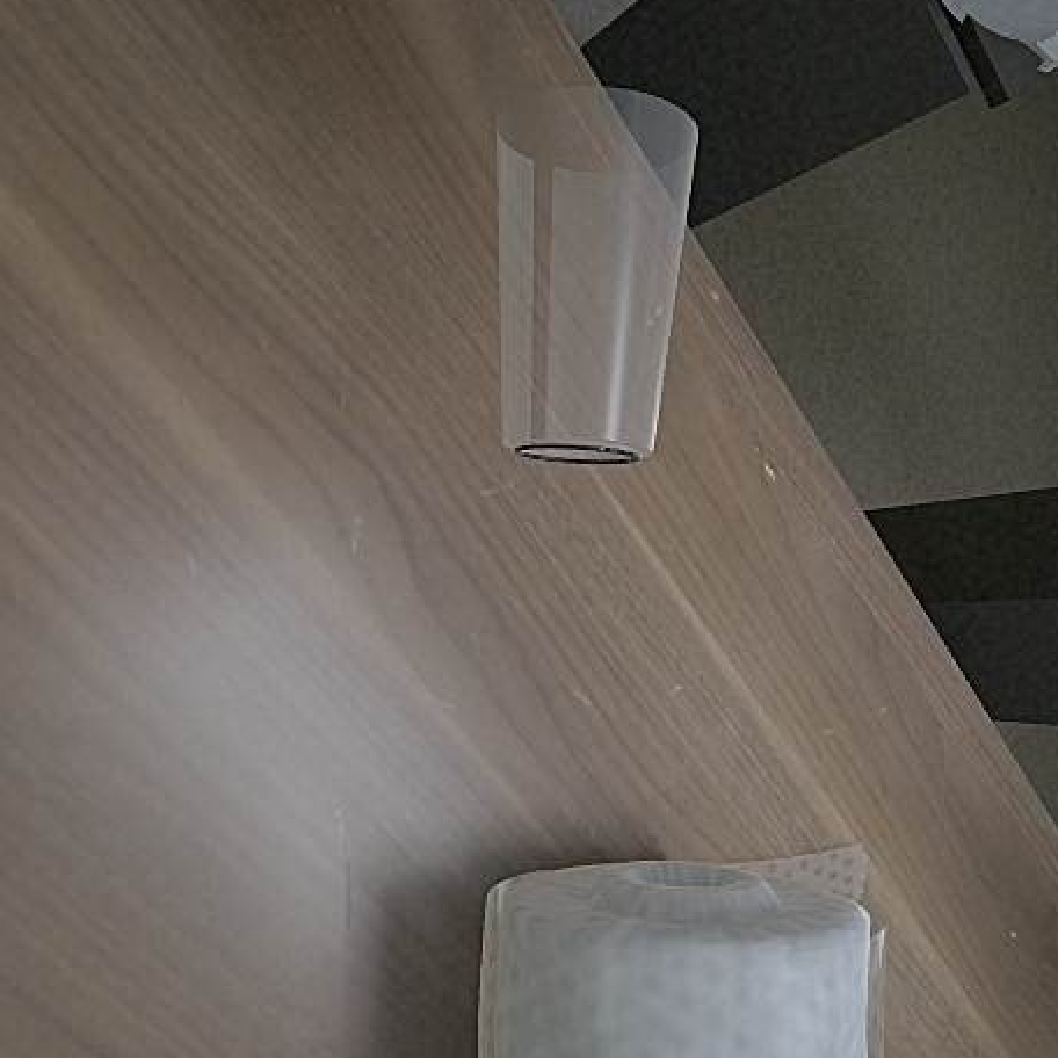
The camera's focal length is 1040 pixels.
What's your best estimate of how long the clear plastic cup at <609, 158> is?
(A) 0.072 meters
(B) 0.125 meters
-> B
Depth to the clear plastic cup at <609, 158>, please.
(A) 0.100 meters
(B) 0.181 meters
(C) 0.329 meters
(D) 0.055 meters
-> C
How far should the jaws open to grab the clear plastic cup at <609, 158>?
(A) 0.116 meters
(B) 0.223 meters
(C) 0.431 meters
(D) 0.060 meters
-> D
